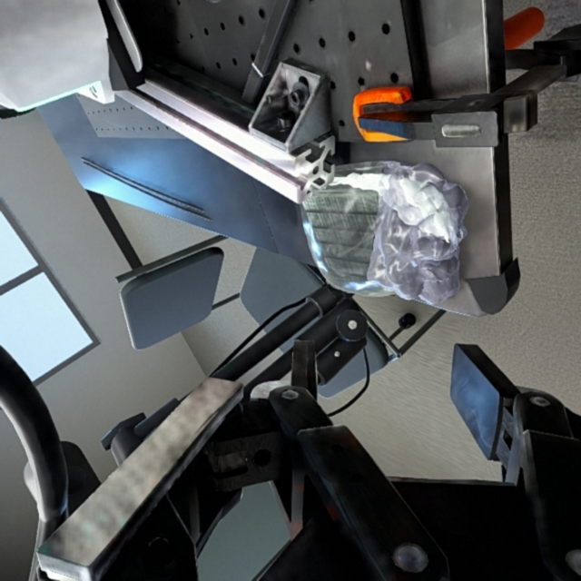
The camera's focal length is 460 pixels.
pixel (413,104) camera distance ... 251 mm
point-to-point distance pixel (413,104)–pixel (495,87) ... 41 mm
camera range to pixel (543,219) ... 1096 mm
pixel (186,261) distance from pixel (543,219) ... 844 mm
